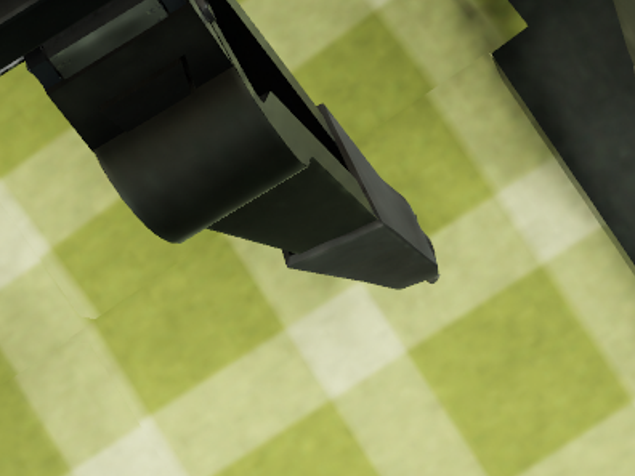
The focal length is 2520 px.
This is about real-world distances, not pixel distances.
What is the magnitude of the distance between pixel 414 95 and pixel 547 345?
4.6cm

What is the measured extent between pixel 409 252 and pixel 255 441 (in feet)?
0.203

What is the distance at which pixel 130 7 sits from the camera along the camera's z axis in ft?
0.925

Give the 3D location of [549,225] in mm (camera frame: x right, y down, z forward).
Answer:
(37, -2, 399)

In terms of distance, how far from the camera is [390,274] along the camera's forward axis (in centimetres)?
35.0

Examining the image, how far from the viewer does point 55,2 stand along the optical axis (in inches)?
10.91

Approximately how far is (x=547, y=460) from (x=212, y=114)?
121 mm

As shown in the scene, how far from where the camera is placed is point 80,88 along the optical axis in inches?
11.31

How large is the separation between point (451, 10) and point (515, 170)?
29 millimetres

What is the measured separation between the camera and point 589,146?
40.7 cm

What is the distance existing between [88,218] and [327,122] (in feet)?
0.226

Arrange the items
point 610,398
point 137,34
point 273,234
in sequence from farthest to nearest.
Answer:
point 610,398 → point 273,234 → point 137,34

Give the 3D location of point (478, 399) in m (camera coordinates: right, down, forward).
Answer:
(0.025, 0.025, 0.395)

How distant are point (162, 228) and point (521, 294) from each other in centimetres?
11.4

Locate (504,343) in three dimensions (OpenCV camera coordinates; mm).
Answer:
(29, 17, 396)

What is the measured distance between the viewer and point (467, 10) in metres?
0.408

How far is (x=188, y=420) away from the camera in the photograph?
15.68 inches

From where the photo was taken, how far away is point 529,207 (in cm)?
40.0

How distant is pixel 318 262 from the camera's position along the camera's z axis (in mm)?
336

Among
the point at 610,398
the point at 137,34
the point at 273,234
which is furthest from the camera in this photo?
the point at 610,398

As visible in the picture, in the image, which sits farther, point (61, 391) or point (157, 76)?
point (61, 391)

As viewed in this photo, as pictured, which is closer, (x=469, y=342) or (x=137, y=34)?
(x=137, y=34)

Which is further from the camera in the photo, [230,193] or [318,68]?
[318,68]
